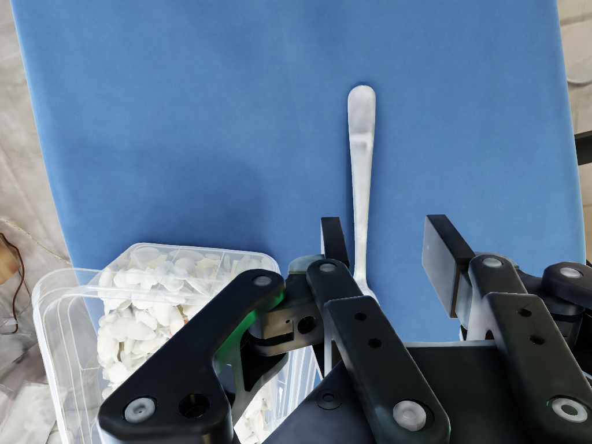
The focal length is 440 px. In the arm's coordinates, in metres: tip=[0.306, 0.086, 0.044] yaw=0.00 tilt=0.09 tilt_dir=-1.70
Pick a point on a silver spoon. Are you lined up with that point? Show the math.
Silver spoon: at (365, 140)
Spot straight below the gripper: (361, 167)
Offset right in the picture ≈ 0.002 m
Offset up in the picture ≈ 0.015 m
Picture right, in the arm's axes = (cos(yaw), sin(yaw)) = (cos(0.00), sin(0.00)) = (1.000, 0.000)
Picture up, in the arm's axes = (-sin(yaw), cos(yaw)) = (0.000, 1.000)
Move = offset right × picture right + offset up × picture up = 0.002 × (1.000, 0.000) + 0.015 × (0.000, 1.000) = (0.002, 0.015) m
Target = tip + move = (0.306, 0.086) + (0.002, 0.015) = (0.308, 0.101) m
Length of the move = √(0.002² + 0.015²) = 0.015 m
Lined up (within 0.02 m)? 0.015 < 0.02, so yes
